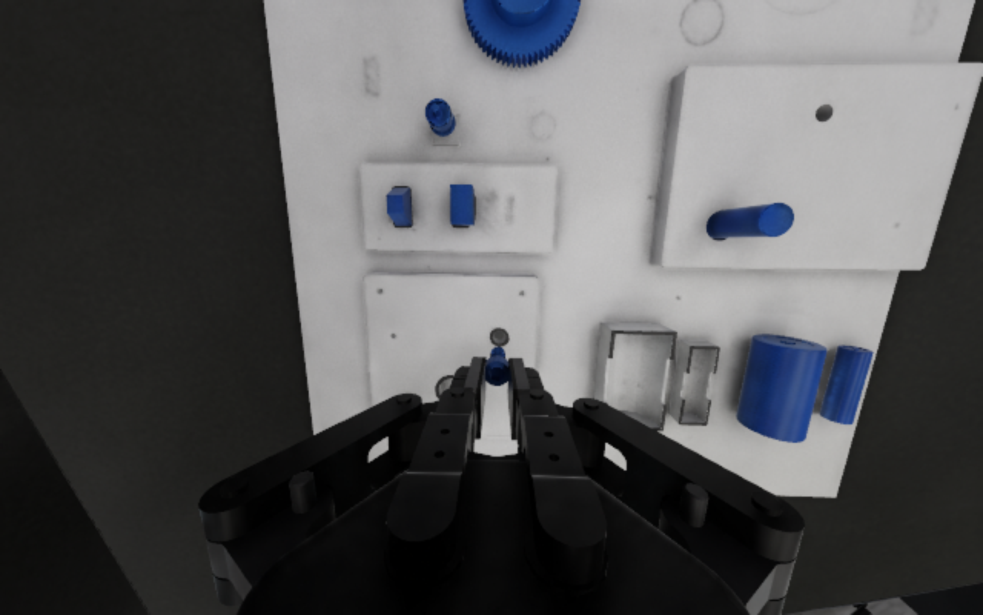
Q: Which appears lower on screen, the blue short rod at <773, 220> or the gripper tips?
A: The gripper tips
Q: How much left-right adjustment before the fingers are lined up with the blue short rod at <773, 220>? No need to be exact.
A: Right: 0.13 meters
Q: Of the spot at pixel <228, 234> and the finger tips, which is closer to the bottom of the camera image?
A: The finger tips
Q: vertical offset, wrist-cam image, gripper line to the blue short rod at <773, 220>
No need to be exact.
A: Up: 0.08 meters
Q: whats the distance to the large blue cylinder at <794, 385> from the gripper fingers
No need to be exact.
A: 0.17 meters
